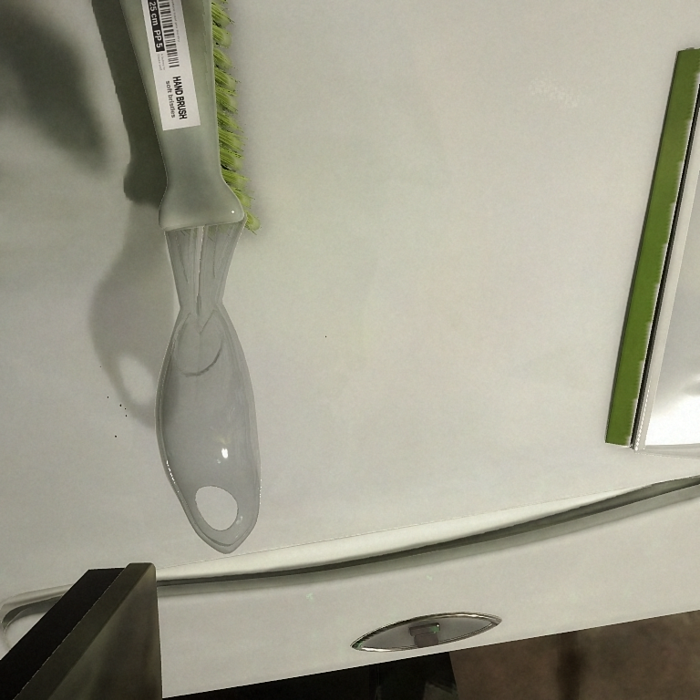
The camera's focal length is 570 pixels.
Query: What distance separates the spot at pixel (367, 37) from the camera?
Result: 28.5 cm
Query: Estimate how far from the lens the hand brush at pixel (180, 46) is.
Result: 23.8 cm
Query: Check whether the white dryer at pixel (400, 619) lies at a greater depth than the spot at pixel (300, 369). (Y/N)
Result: Y
